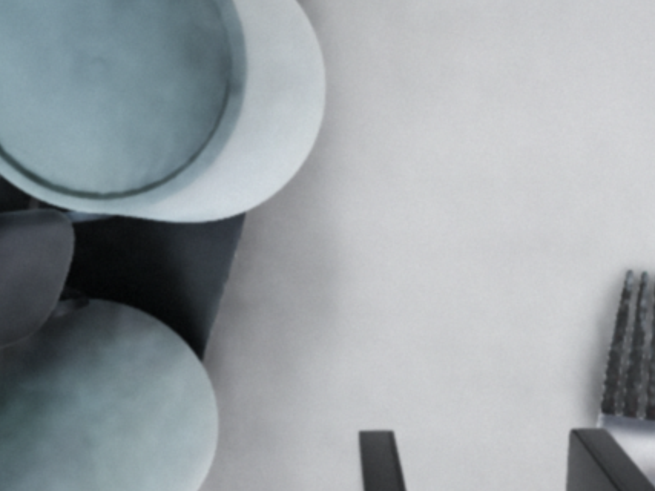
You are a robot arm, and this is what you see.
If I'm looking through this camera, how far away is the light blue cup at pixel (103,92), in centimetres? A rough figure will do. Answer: 16 centimetres
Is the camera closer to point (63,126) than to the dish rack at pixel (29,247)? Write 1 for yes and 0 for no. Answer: 1
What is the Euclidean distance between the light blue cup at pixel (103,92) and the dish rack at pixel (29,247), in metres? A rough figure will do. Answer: 0.08 metres
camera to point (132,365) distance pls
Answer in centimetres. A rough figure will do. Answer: 26 centimetres
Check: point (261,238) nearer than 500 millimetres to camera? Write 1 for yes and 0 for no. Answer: 1
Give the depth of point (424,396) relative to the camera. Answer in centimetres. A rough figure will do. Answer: 31 centimetres
